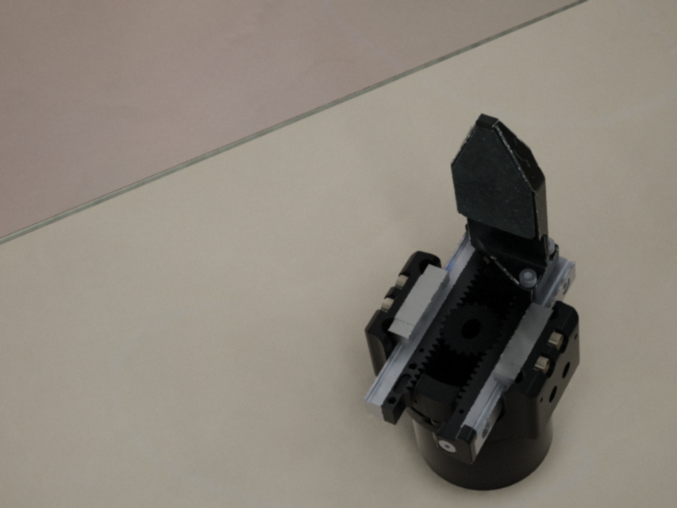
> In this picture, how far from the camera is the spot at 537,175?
Depth: 46.3 cm.
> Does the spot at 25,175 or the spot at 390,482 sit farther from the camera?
The spot at 25,175 is deeper.
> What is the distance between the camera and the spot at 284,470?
The spot at 284,470 sits about 55.7 cm away.
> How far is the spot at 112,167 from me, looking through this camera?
Somewhere near 65.4 cm.
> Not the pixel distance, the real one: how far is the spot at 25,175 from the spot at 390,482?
Close to 22.0 cm.
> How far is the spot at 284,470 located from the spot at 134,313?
Best guess: 9.6 cm.
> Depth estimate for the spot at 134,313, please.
It's 60.8 cm away.
